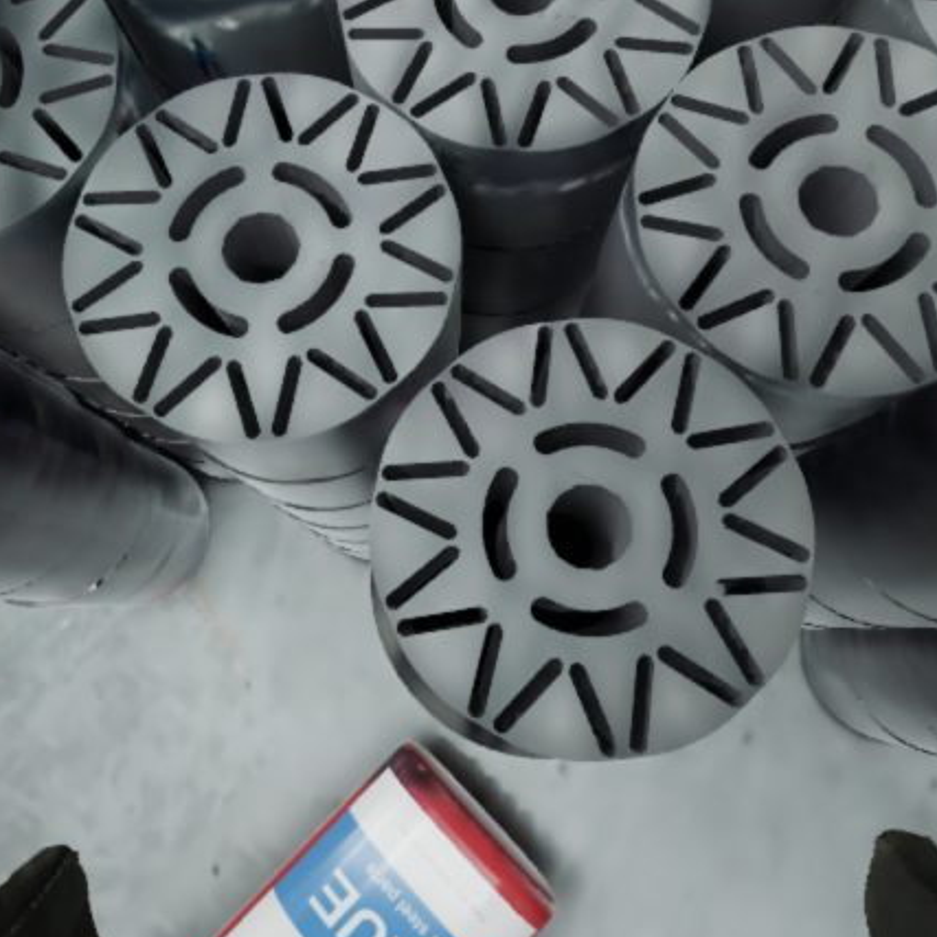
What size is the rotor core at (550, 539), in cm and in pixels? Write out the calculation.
True size: about 7.4 cm
Opposite edges: (369, 539), (813, 539)
Size in pixels = 813 - 369 = 444 px
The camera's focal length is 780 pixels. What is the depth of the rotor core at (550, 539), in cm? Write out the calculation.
Depth = focal length * true size / size in pixels = 780 * 7.4 / 444 = 13.0 cm
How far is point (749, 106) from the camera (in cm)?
15.5
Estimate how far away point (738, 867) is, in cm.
34.0
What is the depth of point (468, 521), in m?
0.133
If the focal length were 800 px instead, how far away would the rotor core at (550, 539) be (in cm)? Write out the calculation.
Depth = focal length * true size / size in pixels = 800 * 7.4 / 444 = 13.3 cm
